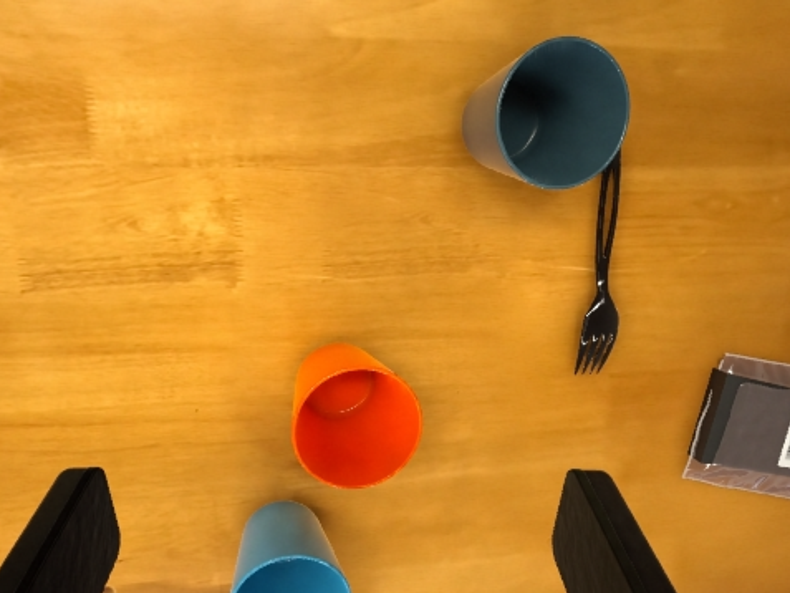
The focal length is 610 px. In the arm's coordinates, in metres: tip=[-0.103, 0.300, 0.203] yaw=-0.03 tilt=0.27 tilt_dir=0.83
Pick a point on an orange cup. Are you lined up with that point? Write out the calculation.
Orange cup: pixel (353, 406)
Going straight down, the gripper lands at: (269, 257)
Error right in the picture ≈ 0.055 m
Error up in the picture ≈ -0.107 m
Picture right, in the arm's axes = (cos(yaw), sin(yaw)) = (cos(-0.03), sin(-0.03)) = (1.000, -0.030)
Picture up, in the arm's axes = (-sin(yaw), cos(yaw)) = (0.030, 1.000)
Move = error right × picture right + error up × picture up = 0.055 × (1.000, -0.030) + (-0.107) × (0.030, 1.000) = (0.052, -0.109) m
Goal = tip + move = (-0.103, 0.300) + (0.052, -0.109) = (-0.051, 0.191) m
Distance to move = √(0.052² + (-0.109)²) = 0.121 m
Lined up (within 0.02 m)? 0.121 ≥ 0.02, so no
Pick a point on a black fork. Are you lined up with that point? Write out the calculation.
Black fork: pixel (598, 325)
Going straight down, the gripper lands at: (269, 257)
Error right in the picture ≈ 0.231 m
Error up in the picture ≈ -0.053 m
Picture right, in the arm's axes = (cos(yaw), sin(yaw)) = (cos(-0.03), sin(-0.03)) = (1.000, -0.030)
Picture up, in the arm's axes = (-sin(yaw), cos(yaw)) = (0.030, 1.000)
Move = error right × picture right + error up × picture up = 0.231 × (1.000, -0.030) + (-0.053) × (0.030, 1.000) = (0.229, -0.060) m
Goal = tip + move = (-0.103, 0.300) + (0.229, -0.060) = (0.126, 0.240) m
Distance to move = √(0.229² + (-0.060)²) = 0.237 m
Lined up (within 0.02 m)? 0.237 ≥ 0.02, so no
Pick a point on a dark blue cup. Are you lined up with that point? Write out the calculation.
Dark blue cup: pixel (585, 105)
Going straight down, the gripper lands at: (269, 257)
Error right in the picture ≈ 0.184 m
Error up in the picture ≈ 0.093 m
Picture right, in the arm's axes = (cos(yaw), sin(yaw)) = (cos(-0.03), sin(-0.03)) = (1.000, -0.030)
Picture up, in the arm's axes = (-sin(yaw), cos(yaw)) = (0.030, 1.000)
Move = error right × picture right + error up × picture up = 0.184 × (1.000, -0.030) + 0.093 × (0.030, 1.000) = (0.187, 0.087) m
Goal = tip + move = (-0.103, 0.300) + (0.187, 0.087) = (0.084, 0.387) m
Distance to move = √(0.187² + 0.087²) = 0.206 m
Lined up (within 0.02 m)? 0.206 ≥ 0.02, so no
